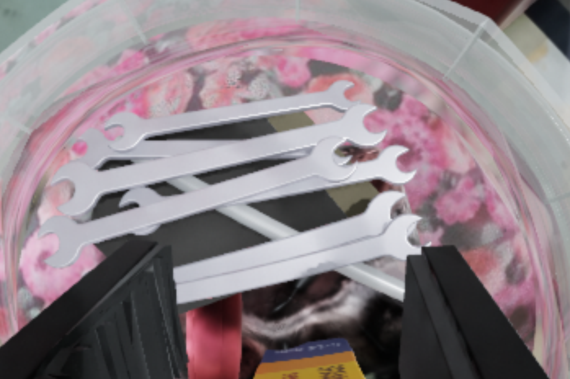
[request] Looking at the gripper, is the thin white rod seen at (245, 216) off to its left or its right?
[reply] left
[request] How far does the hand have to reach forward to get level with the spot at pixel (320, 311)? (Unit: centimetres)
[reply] 9.5
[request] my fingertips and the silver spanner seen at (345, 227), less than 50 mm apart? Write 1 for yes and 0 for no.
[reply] 1
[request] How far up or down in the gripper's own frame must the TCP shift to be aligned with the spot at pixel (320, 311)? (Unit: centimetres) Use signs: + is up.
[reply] -5.7
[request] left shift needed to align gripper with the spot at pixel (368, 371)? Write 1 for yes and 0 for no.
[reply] 0
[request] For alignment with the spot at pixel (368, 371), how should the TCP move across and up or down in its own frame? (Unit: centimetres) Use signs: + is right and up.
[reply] (2.4, -8.7)
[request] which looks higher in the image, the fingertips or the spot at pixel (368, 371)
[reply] the fingertips
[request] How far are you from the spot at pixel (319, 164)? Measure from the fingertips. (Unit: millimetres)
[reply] 47
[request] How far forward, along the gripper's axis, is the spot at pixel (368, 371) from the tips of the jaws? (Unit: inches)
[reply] 3.5
